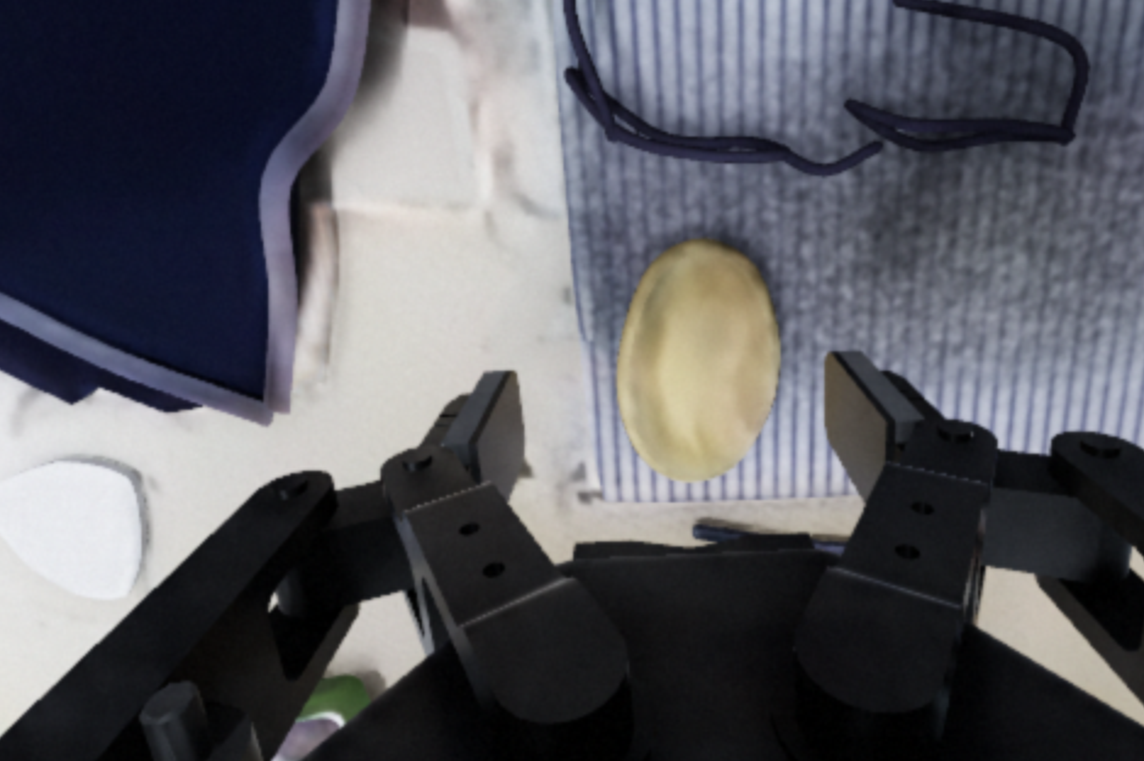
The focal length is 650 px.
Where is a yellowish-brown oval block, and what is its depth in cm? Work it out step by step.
Position in the image: (720, 371)
Edges: (698, 239), (698, 482)
Apparent span = 482 - 239 = 243 px
Actual span ≈ 7.5 cm
Depth = focal length * actual span / apparent span = 650 * 7.5 / 243 = 20.1 cm
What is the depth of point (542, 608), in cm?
6.3
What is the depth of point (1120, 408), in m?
0.197
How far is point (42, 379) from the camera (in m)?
0.202
